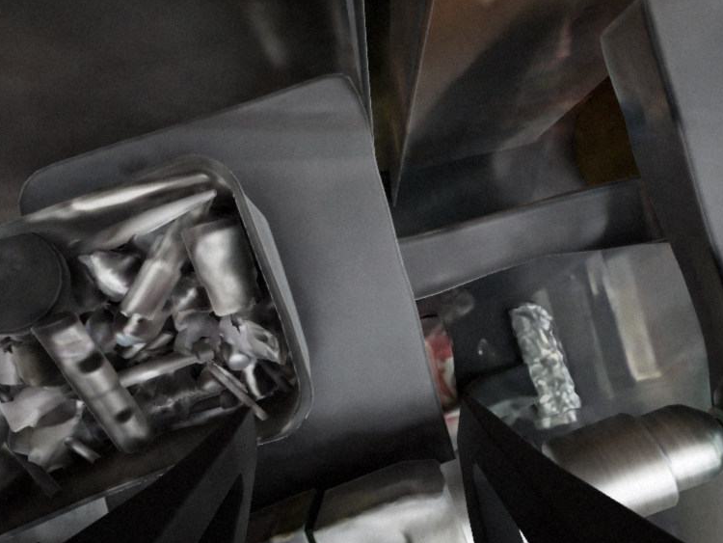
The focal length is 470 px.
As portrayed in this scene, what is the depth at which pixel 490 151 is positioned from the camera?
2.330 feet

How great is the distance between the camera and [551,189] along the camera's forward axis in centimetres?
71.1

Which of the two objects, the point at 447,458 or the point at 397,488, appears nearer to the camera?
the point at 397,488

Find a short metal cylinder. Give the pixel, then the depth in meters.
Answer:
[229, 264], 0.179 meters

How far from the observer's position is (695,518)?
2.328ft

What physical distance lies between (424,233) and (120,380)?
0.169 metres

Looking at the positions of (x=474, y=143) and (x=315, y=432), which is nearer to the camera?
(x=315, y=432)

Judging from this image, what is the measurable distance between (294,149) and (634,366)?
0.693 meters

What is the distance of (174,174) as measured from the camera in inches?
7.05

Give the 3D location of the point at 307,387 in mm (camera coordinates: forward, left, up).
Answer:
(168, 20, -42)

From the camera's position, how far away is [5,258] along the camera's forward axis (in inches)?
6.80

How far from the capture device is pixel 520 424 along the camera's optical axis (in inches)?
28.04

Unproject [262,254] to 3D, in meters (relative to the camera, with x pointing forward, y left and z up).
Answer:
(0.169, 0.036, 0.006)

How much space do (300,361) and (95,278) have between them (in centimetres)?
9.1

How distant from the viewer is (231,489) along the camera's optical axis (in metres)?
0.100

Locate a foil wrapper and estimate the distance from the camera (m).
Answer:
(533,334), 0.707 m

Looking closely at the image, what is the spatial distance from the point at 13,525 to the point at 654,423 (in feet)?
0.813

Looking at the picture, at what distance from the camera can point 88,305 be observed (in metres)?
0.189

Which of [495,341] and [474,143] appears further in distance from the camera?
[495,341]
